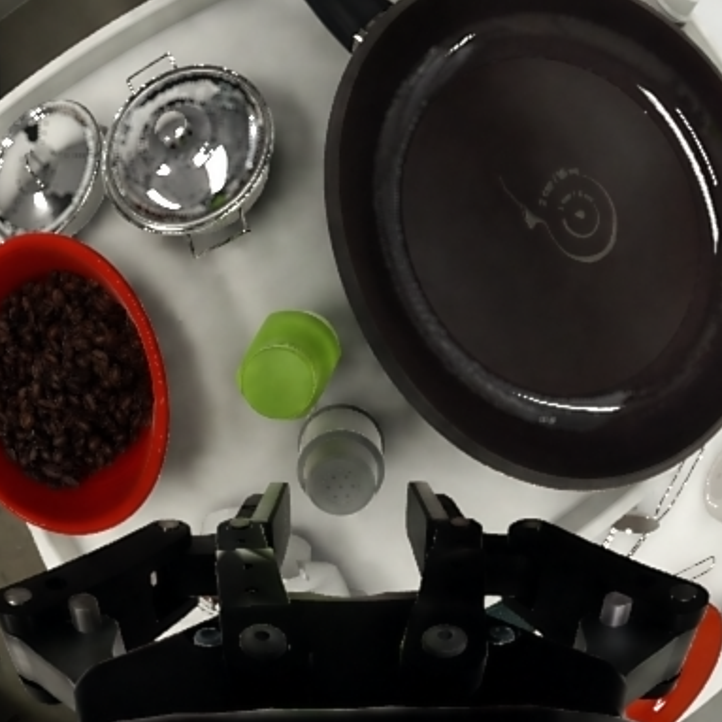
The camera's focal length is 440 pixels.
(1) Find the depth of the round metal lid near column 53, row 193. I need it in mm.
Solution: 202 mm
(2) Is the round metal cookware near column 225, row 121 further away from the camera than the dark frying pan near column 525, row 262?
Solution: No
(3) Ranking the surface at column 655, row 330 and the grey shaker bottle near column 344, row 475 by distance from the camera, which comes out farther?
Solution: The surface at column 655, row 330
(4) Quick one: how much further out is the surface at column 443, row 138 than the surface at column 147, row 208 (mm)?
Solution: 41 mm
